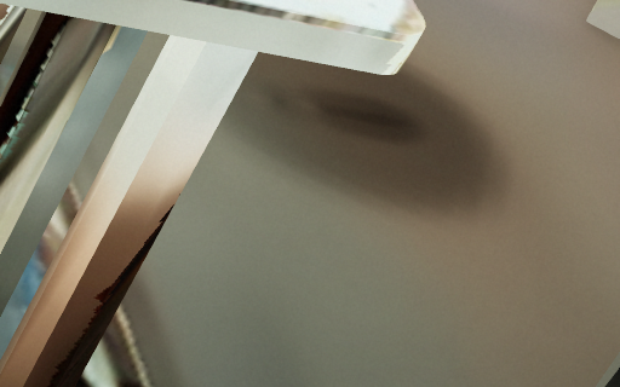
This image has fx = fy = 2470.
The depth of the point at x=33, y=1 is 809 mm.
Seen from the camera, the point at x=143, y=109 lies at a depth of 920 mm.
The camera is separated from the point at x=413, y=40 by 878 mm.
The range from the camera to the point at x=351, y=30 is 863 mm.
